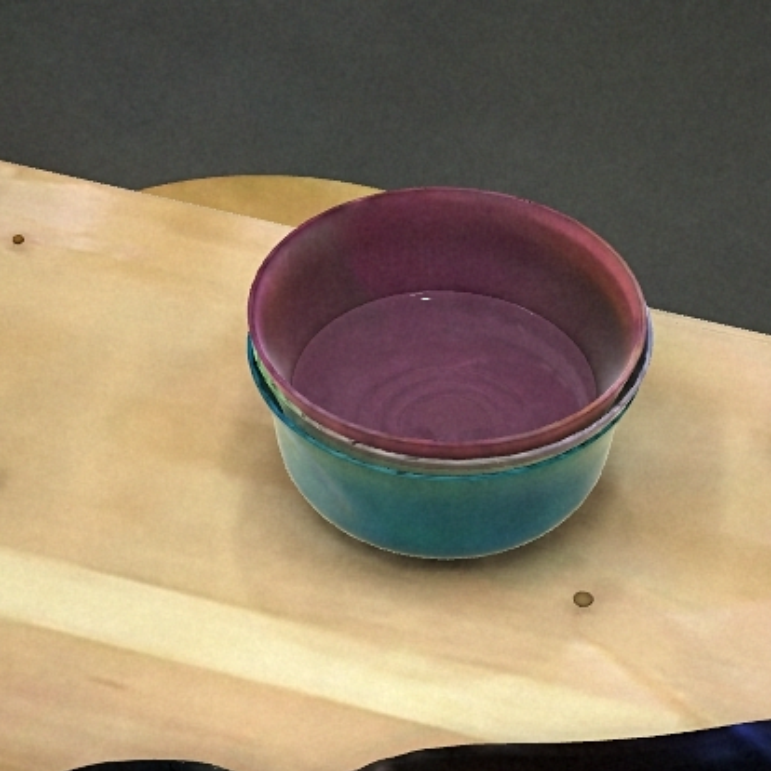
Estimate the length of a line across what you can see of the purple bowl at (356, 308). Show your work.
True span ≈ 12.1 cm
Edge pixels: (248, 323), (647, 323)
Span in pixels = 647 − 248 = 399 px
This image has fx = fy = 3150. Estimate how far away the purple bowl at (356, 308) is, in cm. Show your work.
Distance from the camera = focal length × true span ÷ span in pixels = 3150 × 12.1 ÷ 399 = 95.5 cm
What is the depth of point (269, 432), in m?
1.000
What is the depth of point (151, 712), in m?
0.912
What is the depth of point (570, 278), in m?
0.985
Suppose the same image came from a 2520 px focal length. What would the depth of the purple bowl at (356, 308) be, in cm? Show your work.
Distance from the camera = focal length × true span ÷ span in pixels = 2520 × 12.1 ÷ 399 = 76.4 cm
